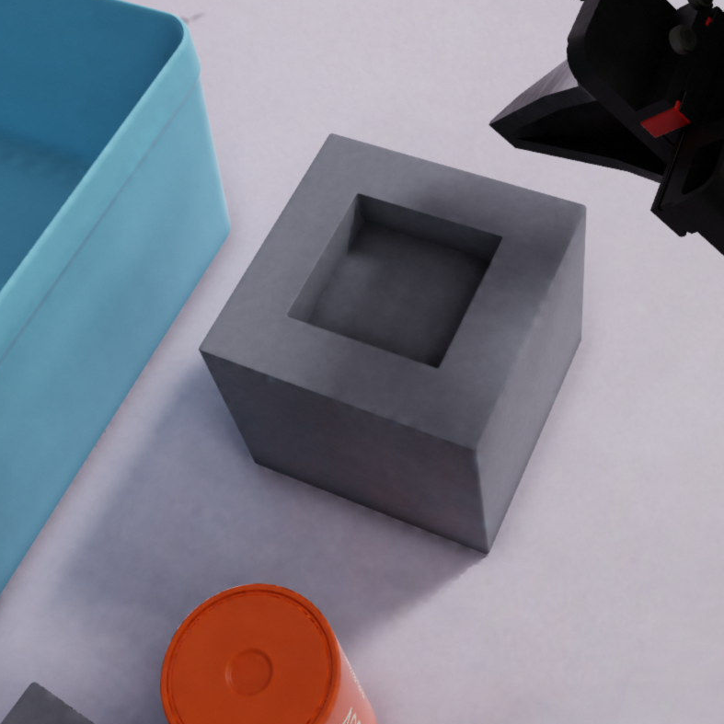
Camera-to-spot at (439,28) range?
(1) 1972 mm (2) 3850 mm (3) 517 mm (4) 1010 mm
(3)
Please estimate how far the spot at (594,188) lies from the spot at (655,637).
(1) 95 mm (2) 179 mm
(2)
camera to the spot at (561,297) distance pls
(1) 369 mm (2) 180 mm
(1)
What distance is the spot at (652,485) from the camera at?
(1) 397 mm (2) 836 mm
(1)
The spot at (613,600) — depth?
(1) 260 mm (2) 380 mm (3) 177 mm
(2)
Give me the depth of the spot at (655,637).
(1) 372 mm (2) 789 mm
(1)
Say the depth of the spot at (580,282).
(1) 390 mm (2) 197 mm
(1)
Distance from the spot at (439,28) to the spot at (561,297)?
(1) 198 mm (2) 327 mm (3) 894 mm (4) 541 mm
(1)
